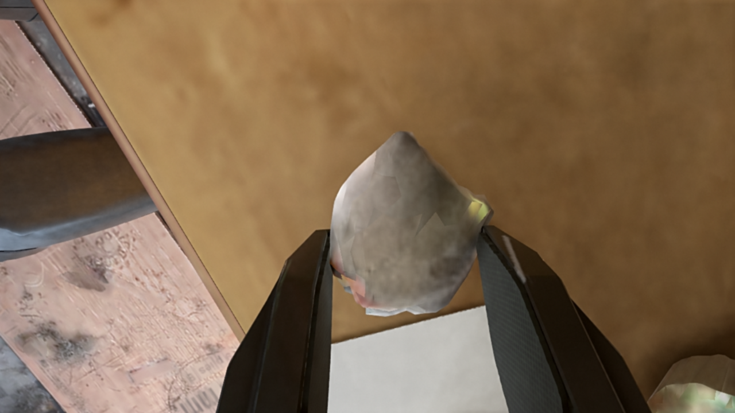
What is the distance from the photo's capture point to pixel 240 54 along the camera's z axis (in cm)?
16.7

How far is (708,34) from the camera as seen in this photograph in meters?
0.159

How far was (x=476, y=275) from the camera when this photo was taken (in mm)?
186

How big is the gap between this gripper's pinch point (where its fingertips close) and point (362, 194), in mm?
25

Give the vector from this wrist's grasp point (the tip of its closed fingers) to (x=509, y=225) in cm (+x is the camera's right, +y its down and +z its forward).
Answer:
(5.5, 0.1, 7.3)

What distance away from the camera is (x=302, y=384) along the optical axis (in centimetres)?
6.1

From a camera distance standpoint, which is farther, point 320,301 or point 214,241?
point 214,241

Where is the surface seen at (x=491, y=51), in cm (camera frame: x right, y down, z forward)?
(5.2, -6.5, 16.3)

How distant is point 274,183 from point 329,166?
2.7 cm

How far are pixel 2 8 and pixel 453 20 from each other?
479mm

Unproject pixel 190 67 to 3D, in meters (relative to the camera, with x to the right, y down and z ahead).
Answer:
(-0.077, -0.060, 0.169)

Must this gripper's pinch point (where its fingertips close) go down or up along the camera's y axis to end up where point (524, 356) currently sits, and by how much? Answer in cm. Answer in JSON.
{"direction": "down", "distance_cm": 2.0}

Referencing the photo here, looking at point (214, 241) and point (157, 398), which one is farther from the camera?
point (157, 398)

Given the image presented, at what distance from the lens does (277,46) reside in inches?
6.53

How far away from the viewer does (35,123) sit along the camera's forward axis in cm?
97.9

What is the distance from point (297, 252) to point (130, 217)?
14.55 inches

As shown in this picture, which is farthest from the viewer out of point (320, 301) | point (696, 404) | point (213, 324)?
point (213, 324)

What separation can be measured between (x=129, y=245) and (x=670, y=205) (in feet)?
3.814

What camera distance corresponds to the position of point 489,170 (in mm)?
174

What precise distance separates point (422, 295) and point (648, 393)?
0.603 ft

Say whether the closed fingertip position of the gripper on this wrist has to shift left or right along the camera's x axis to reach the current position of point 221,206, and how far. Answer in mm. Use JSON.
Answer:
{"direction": "left", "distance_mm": 79}

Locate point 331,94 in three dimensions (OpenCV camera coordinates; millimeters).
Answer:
(-16, -49, 170)

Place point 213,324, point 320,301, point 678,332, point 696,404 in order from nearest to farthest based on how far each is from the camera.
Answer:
point 320,301 → point 696,404 → point 678,332 → point 213,324

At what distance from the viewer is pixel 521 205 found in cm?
17.8

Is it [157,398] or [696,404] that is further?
[157,398]

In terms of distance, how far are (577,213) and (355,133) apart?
0.352 feet

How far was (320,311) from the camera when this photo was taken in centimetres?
7.5
